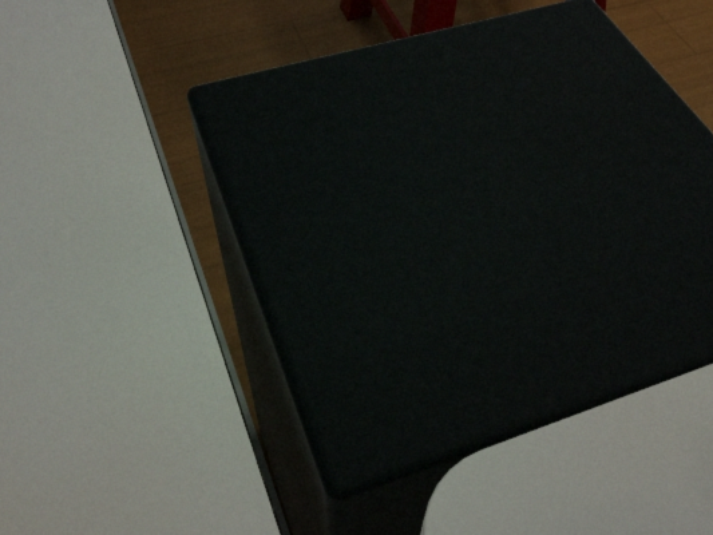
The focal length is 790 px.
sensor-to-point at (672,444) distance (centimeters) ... 24.6
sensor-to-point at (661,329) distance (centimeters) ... 45.9
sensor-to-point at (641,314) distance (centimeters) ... 46.5
